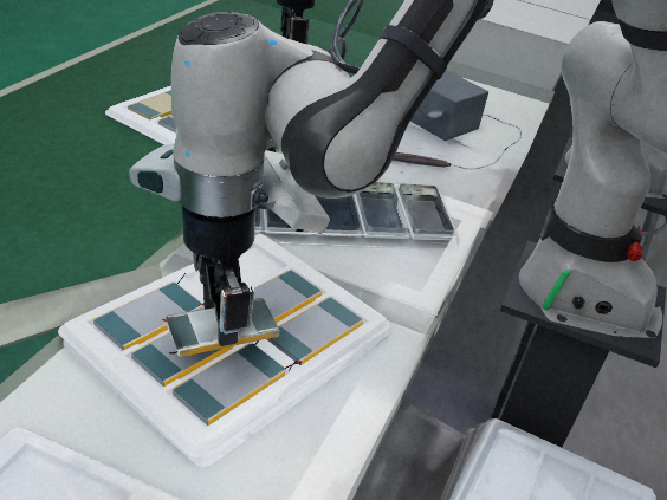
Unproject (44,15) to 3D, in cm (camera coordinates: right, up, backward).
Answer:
(-65.9, 53.3, -173.5)

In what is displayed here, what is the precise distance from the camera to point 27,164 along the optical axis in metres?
1.219

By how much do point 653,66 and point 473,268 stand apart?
1.651m

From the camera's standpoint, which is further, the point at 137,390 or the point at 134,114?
the point at 134,114

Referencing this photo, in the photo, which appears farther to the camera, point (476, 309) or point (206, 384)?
point (476, 309)

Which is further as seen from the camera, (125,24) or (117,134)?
(125,24)

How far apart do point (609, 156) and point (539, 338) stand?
303 millimetres

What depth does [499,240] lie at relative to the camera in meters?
2.619

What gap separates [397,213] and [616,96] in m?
0.433

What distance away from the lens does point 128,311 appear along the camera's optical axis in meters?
0.924

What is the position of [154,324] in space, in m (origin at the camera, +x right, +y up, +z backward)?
(-0.219, -0.092, -0.911)

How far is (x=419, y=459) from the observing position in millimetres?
1084

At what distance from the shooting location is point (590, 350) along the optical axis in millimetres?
1082

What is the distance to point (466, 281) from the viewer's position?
7.838 feet

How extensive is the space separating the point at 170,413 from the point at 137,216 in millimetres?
425

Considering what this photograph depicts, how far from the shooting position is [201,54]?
0.639 meters

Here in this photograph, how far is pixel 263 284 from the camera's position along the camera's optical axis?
3.287 feet

